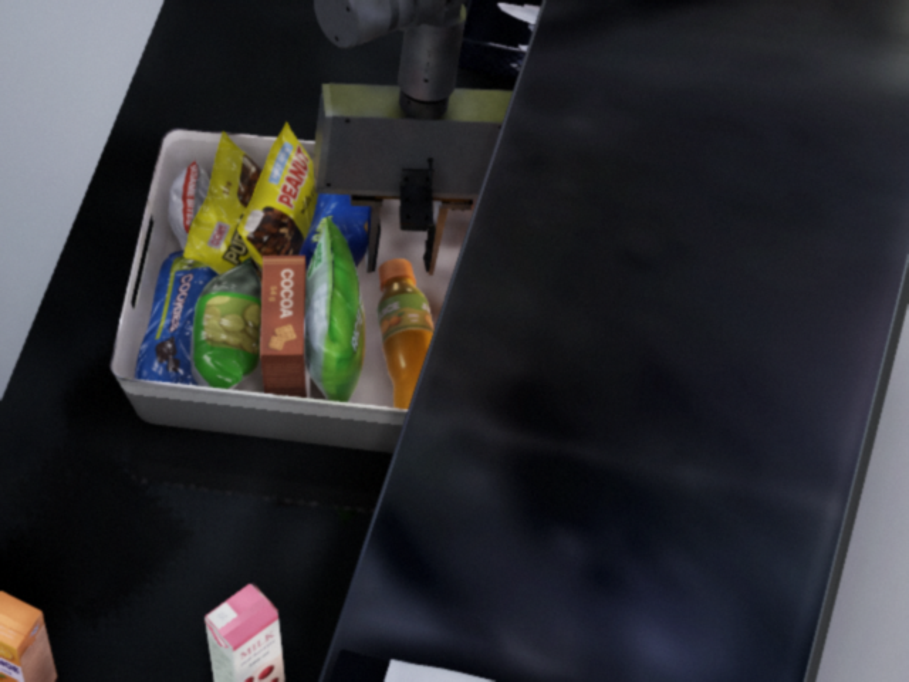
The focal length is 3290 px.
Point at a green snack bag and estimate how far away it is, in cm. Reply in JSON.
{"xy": [328, 318], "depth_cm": 265.3}
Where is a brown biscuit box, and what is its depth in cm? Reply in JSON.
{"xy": [277, 299], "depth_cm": 269.5}
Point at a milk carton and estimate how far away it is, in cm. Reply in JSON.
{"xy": [240, 621], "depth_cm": 254.9}
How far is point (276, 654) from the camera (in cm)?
260.4
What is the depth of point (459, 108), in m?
2.692
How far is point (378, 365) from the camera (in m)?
2.801
